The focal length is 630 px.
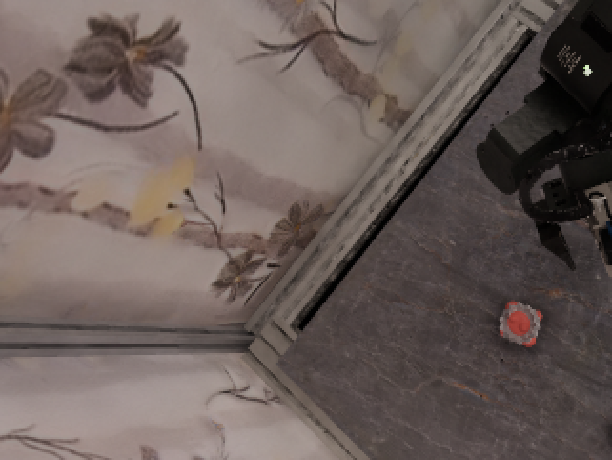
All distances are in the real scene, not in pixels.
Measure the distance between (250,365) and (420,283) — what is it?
300mm

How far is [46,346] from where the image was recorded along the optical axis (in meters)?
0.705

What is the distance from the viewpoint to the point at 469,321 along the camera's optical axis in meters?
0.835

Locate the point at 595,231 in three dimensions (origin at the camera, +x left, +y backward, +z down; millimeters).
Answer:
(-270, -551, 1)

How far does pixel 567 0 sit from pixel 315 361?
0.628 meters

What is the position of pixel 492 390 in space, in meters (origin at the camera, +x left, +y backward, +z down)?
(-0.251, -0.803, 0.216)

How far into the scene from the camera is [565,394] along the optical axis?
760 mm

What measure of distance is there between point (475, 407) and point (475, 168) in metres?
0.333

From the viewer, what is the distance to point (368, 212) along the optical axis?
3.138ft

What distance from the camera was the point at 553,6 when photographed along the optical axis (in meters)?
0.885

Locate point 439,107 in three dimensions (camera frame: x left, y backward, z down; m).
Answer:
(-0.205, -0.950, -0.185)

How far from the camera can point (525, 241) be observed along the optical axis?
82.1 centimetres

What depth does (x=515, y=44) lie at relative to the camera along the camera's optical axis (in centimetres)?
89.6

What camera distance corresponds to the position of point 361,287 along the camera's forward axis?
91.7 centimetres

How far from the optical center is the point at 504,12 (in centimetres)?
94.0

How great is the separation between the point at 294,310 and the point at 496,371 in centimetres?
32.4

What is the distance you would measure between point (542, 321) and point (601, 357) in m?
0.089

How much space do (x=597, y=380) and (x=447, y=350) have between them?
205 millimetres
